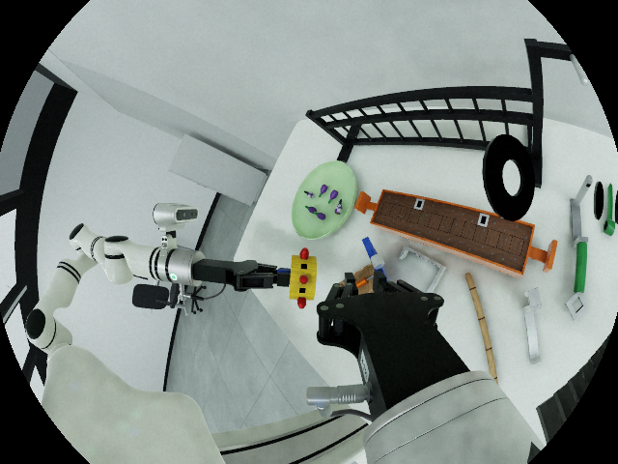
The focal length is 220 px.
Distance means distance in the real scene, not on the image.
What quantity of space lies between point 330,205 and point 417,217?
0.230 m

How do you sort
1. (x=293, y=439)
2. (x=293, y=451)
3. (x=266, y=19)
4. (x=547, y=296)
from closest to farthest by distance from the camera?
1. (x=547, y=296)
2. (x=266, y=19)
3. (x=293, y=451)
4. (x=293, y=439)

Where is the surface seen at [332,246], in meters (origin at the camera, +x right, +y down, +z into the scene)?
(0.050, 0.030, 0.461)

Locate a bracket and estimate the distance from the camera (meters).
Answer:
(532, 333), 0.150 meters

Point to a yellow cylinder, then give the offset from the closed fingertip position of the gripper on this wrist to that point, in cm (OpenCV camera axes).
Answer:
[295, 289], offset (-6.9, 3.3, 9.7)

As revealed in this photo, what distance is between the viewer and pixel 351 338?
131mm

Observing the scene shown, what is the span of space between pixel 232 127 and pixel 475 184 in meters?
1.393

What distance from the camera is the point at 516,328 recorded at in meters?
0.174

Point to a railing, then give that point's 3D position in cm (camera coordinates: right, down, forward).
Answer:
(416, 96), at (14.7, -18.5, 23.5)

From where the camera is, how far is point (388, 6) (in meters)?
0.182

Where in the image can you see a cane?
(493, 372)

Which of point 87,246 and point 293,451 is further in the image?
point 293,451

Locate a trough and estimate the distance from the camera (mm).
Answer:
[465, 236], 239 mm

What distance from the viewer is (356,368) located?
32.7 cm

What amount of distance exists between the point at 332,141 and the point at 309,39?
29.2cm

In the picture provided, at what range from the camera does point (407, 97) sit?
0.807 feet

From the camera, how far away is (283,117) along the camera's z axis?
817mm

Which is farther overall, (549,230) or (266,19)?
(266,19)

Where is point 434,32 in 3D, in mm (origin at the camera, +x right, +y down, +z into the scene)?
(185, -296, 191)

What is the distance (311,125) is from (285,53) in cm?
30.4

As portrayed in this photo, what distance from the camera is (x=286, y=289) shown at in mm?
528

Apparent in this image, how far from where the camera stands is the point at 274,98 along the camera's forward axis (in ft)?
2.184
